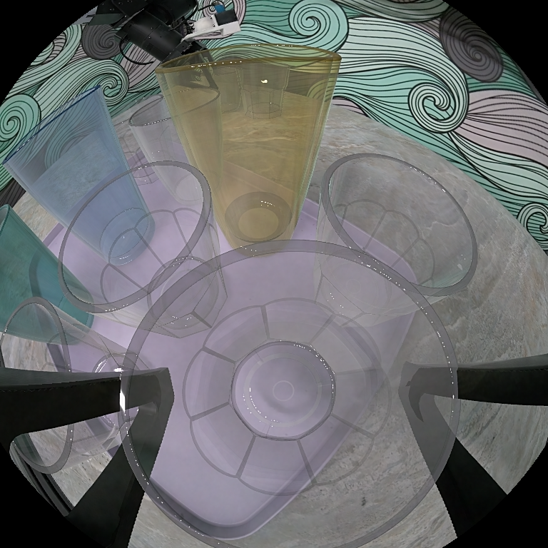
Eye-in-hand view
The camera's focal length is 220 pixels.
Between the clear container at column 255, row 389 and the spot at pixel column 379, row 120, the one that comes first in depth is the clear container at column 255, row 389.
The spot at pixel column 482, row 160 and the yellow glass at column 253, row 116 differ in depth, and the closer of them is the yellow glass at column 253, row 116.
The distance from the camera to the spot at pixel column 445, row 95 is 8.6 inches.
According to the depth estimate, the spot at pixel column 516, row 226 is 8.6 inches from the camera.
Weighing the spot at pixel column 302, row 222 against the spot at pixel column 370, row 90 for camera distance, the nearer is the spot at pixel column 302, row 222.
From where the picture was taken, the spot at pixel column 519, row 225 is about 8.7 inches away.
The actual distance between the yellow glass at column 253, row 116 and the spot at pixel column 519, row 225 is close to 19.4 inches.
